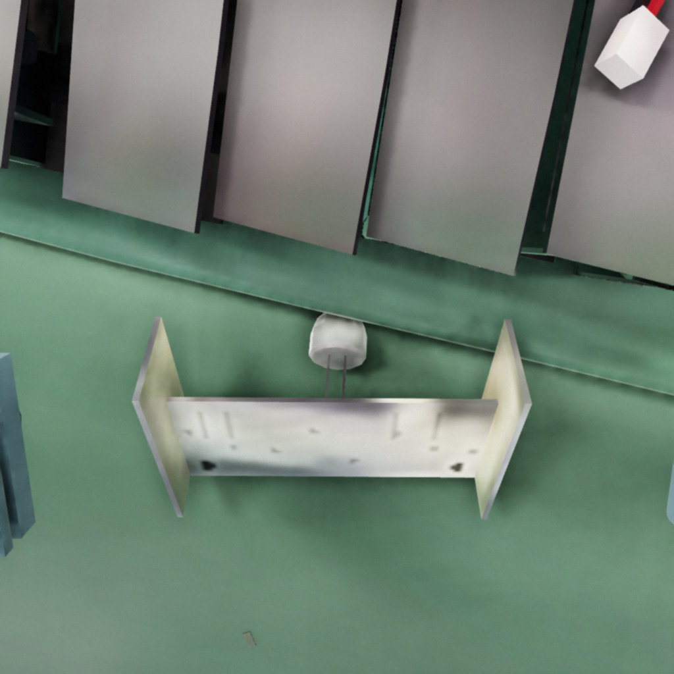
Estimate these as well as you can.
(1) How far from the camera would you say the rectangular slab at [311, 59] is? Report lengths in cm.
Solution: 8.1
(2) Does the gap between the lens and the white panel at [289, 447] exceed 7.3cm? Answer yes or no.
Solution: Yes
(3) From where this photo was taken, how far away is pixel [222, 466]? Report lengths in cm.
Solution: 14.5
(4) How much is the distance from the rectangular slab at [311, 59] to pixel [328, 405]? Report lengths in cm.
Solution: 6.8
